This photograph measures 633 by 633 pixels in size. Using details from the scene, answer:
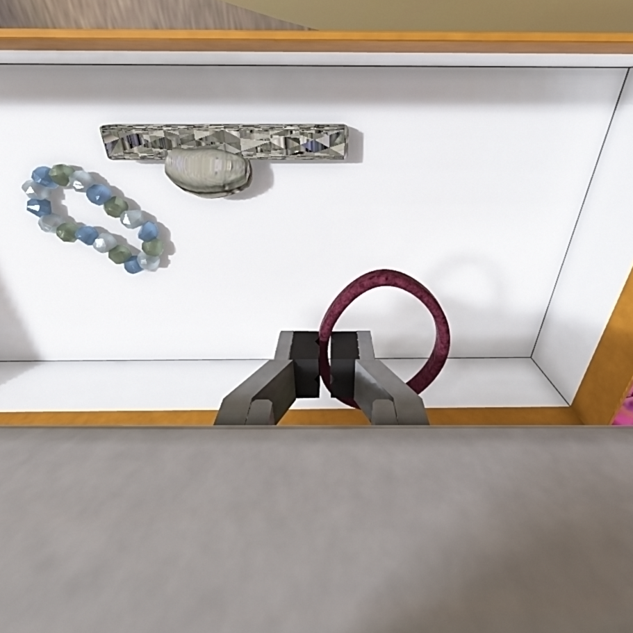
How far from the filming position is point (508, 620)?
0.172ft

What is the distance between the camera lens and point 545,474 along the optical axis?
0.067 metres

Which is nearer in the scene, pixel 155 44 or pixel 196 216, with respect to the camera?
pixel 155 44

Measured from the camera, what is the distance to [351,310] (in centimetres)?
20.6

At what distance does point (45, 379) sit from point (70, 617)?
0.211m

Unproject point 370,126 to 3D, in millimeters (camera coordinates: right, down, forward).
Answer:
(26, -93, 146)

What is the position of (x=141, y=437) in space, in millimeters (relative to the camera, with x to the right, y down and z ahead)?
(-38, 25, 79)

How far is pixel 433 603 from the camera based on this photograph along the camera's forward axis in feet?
0.179

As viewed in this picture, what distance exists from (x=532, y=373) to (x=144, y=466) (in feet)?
0.721

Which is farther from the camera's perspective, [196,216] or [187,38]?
[196,216]

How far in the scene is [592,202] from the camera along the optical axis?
6.17 inches

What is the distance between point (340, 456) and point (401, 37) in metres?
0.106

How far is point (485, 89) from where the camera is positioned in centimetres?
13.5

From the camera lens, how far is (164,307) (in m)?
0.209

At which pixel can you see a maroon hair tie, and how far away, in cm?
[406, 279], 10.4 cm

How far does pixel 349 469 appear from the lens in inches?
2.78

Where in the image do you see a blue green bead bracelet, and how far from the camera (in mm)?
(94, 191), 161 mm

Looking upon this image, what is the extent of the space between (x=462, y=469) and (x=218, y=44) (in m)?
0.125
